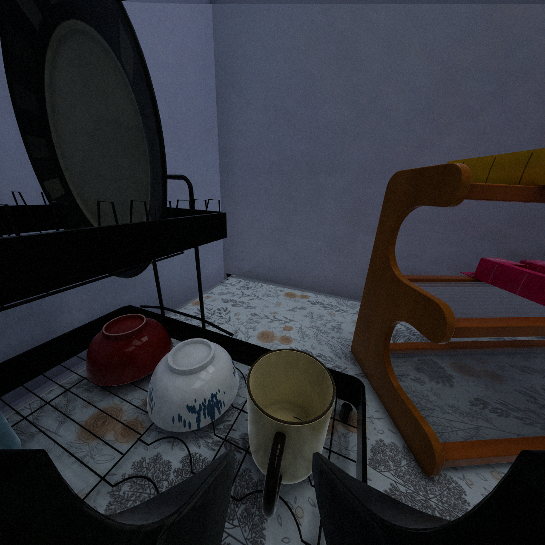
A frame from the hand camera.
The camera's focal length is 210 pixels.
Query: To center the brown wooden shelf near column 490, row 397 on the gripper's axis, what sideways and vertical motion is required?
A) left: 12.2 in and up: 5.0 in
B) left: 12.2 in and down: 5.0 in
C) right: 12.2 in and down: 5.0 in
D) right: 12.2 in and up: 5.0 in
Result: C
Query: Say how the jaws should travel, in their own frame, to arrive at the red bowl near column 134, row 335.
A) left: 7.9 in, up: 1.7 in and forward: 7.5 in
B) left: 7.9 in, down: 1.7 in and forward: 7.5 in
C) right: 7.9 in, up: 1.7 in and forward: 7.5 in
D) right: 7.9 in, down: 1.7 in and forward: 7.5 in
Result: B
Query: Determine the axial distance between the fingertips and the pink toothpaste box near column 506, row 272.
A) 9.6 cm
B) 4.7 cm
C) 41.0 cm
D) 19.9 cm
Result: D
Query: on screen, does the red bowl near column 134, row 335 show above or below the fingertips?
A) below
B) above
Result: B
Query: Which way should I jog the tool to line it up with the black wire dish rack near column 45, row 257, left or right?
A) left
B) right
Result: A
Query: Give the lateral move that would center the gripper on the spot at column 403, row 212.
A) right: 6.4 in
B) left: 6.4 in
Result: A
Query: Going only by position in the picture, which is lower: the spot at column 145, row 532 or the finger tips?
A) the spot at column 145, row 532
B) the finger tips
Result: A
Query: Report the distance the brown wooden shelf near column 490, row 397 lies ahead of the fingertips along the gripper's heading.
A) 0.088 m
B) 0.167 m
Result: B
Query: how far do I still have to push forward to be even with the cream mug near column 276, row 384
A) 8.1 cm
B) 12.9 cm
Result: B
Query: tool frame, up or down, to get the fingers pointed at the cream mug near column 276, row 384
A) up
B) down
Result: B
